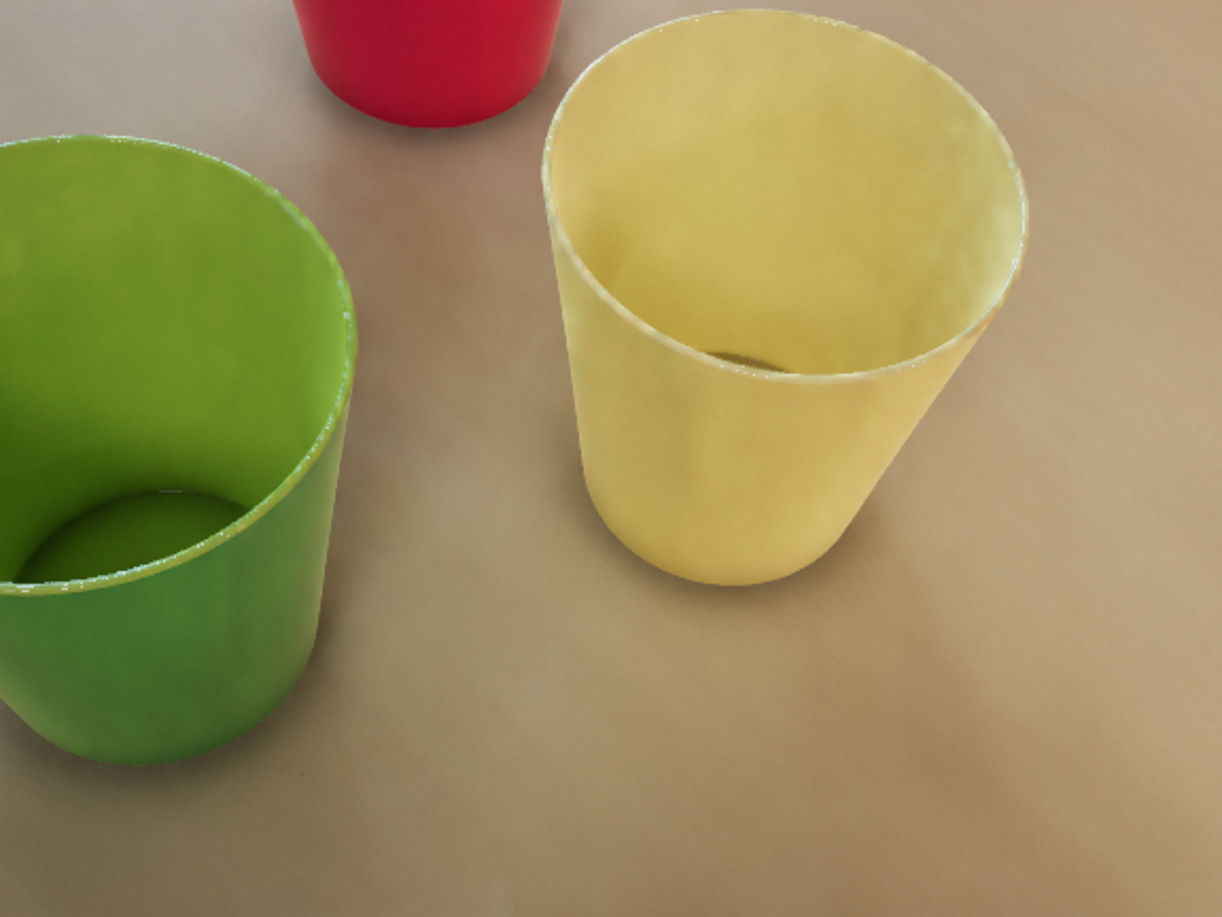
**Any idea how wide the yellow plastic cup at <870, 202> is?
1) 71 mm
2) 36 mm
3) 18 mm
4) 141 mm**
1) 71 mm

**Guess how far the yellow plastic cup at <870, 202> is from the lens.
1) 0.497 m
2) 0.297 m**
2) 0.297 m

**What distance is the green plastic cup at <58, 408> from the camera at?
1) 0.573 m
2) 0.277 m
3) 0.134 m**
2) 0.277 m

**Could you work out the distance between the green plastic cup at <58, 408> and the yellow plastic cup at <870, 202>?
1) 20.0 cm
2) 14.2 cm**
2) 14.2 cm

